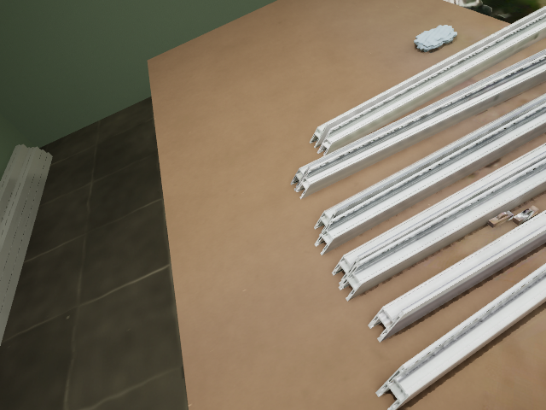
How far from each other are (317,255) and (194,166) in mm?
544

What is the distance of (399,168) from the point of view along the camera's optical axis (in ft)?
2.680

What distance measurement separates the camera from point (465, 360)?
52.8 centimetres

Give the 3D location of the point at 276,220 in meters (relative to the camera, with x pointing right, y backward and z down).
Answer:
(0.009, -0.826, 0.039)

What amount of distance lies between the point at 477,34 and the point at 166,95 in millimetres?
1198

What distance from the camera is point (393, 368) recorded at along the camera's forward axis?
1.803 feet

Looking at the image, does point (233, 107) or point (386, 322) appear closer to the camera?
point (386, 322)

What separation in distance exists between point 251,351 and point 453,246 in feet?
1.448

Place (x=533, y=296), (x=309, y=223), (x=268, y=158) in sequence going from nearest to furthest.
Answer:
1. (x=533, y=296)
2. (x=309, y=223)
3. (x=268, y=158)

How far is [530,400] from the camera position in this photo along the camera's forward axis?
47.5 centimetres

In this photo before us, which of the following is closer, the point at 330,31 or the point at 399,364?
the point at 399,364

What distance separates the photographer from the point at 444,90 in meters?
0.940

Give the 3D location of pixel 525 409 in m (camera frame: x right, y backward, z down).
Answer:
(0.356, -0.470, 0.288)

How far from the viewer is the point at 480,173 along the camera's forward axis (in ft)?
2.425

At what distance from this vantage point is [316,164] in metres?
0.836

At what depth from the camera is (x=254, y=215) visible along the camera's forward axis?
859 millimetres

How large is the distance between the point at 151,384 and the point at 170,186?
928 millimetres
